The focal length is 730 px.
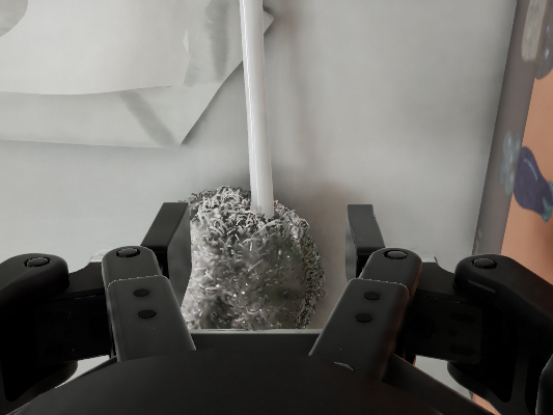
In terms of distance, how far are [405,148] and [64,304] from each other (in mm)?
167

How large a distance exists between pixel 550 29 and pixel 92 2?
0.155 meters

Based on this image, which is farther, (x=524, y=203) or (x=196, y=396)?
(x=524, y=203)

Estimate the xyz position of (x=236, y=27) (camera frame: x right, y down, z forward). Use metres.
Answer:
(-0.015, -0.066, 0.268)

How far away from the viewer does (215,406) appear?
65mm

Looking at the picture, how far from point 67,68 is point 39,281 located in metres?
0.139

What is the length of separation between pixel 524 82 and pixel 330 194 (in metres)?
0.085

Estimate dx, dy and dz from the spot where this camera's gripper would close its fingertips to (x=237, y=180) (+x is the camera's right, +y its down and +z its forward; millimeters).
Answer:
(-13, -19, 81)

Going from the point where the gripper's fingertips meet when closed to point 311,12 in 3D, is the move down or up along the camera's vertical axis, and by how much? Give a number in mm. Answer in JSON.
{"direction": "up", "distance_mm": 80}

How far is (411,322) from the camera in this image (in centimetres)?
15.8

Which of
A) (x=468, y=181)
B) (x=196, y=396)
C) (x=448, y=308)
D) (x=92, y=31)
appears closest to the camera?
(x=196, y=396)

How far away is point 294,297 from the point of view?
262mm

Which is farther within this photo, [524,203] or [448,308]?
[524,203]

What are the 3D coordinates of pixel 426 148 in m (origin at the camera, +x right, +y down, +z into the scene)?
(0.059, -0.023, 0.284)

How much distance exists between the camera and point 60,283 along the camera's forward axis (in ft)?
0.506

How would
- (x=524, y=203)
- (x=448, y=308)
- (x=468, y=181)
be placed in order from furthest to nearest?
(x=468, y=181) > (x=524, y=203) > (x=448, y=308)

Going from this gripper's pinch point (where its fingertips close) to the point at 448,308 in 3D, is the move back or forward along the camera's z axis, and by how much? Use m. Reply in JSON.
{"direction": "back", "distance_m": 0.056}

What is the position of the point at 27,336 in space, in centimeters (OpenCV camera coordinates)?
(-5.2, 2.7, 15.6)

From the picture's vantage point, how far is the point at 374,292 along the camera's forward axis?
13.4 cm

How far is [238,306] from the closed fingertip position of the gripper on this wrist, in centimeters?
5.7

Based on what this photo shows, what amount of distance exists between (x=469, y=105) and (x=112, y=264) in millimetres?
171

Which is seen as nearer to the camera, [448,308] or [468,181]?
[448,308]

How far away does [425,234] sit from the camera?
11.65 inches

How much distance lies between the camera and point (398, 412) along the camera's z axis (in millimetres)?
73

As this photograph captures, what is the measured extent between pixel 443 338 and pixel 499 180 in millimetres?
126

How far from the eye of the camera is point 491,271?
0.151m

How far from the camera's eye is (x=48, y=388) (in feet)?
0.514
